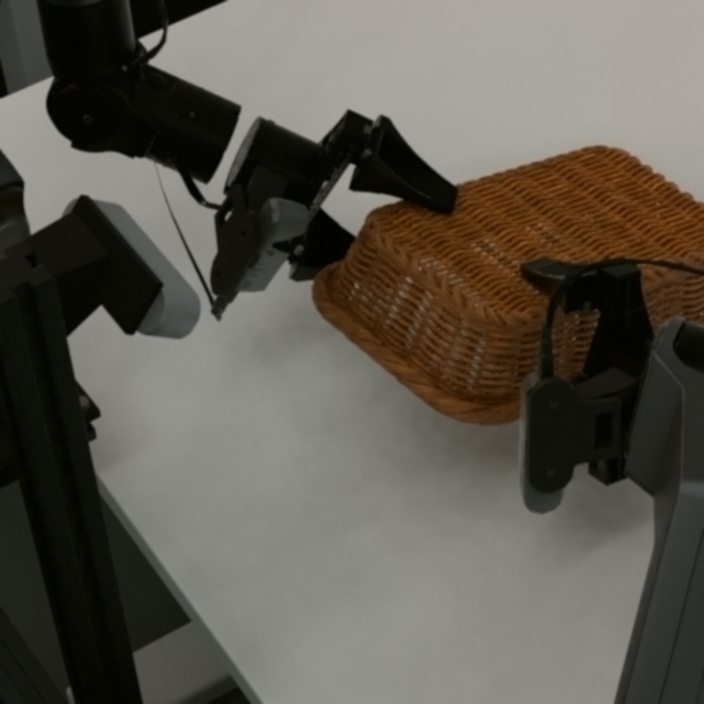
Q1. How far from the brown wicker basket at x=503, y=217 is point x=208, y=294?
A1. 0.22 m

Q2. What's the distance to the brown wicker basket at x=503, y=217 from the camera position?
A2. 1.50 m

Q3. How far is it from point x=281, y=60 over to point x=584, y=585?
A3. 0.56 m

